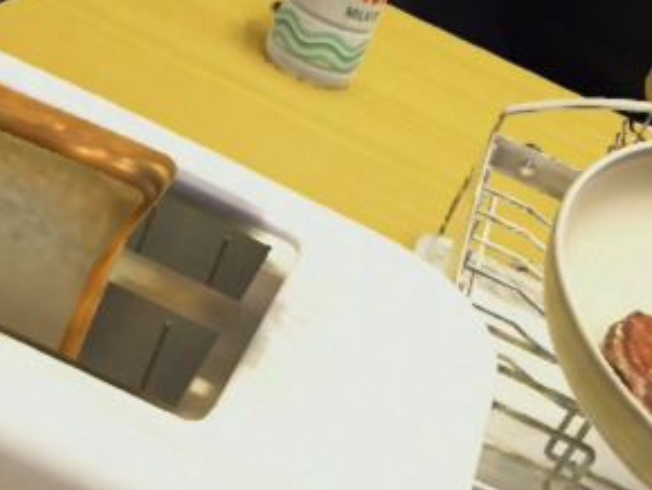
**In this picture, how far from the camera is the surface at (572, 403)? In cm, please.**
47.2

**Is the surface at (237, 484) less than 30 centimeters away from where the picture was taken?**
Yes

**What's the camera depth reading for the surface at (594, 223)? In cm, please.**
49.4

